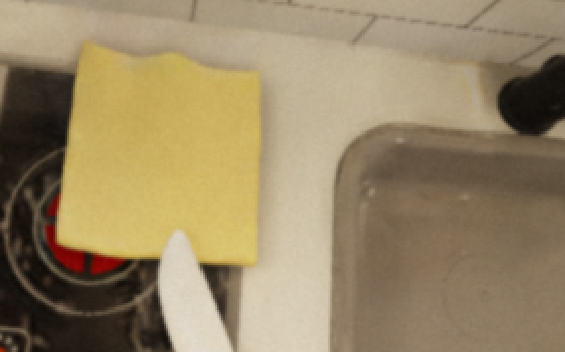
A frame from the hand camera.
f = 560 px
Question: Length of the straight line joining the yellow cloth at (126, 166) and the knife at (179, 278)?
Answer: 6 centimeters

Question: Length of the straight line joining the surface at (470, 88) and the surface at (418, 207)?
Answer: 9 centimeters

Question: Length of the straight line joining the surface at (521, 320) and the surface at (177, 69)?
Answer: 28 centimeters

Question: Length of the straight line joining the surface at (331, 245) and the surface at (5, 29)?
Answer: 22 centimeters

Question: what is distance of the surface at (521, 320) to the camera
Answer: 41 centimeters

